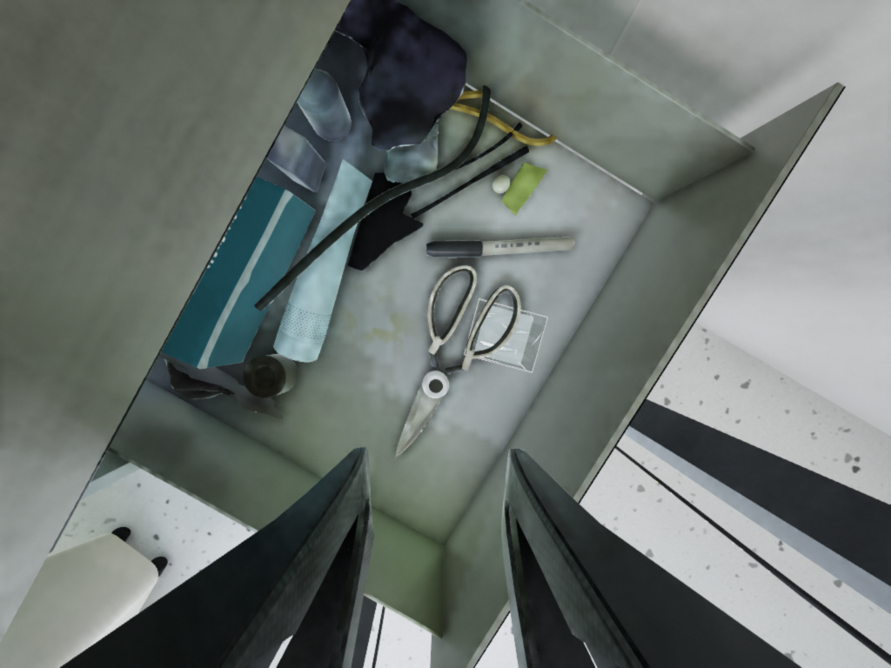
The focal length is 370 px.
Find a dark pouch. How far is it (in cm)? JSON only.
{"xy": [397, 47], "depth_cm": 27.5}
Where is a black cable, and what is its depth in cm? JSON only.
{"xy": [384, 197], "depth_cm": 28.5}
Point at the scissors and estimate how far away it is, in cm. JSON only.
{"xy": [416, 423], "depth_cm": 32.6}
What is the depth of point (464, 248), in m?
0.314
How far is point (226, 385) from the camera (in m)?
0.310
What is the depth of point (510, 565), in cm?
8.1
